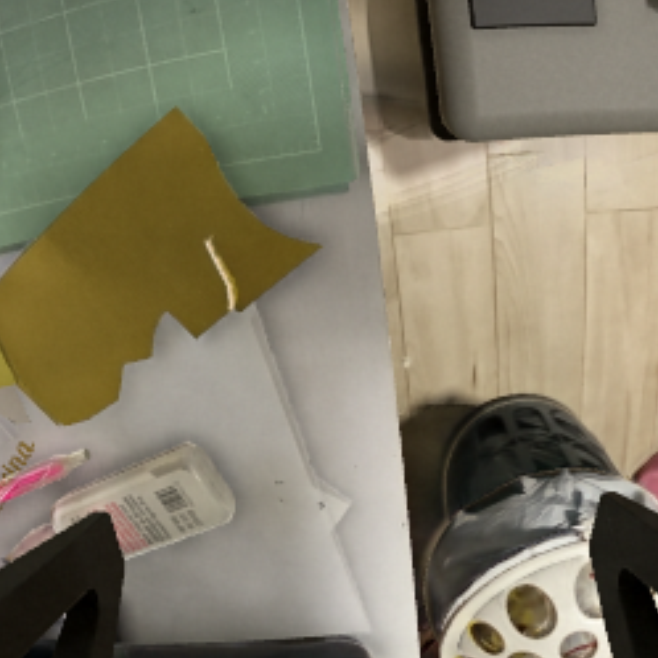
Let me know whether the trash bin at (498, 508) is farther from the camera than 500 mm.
yes
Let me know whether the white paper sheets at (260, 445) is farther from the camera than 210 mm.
yes
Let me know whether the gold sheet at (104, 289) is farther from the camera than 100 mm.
yes
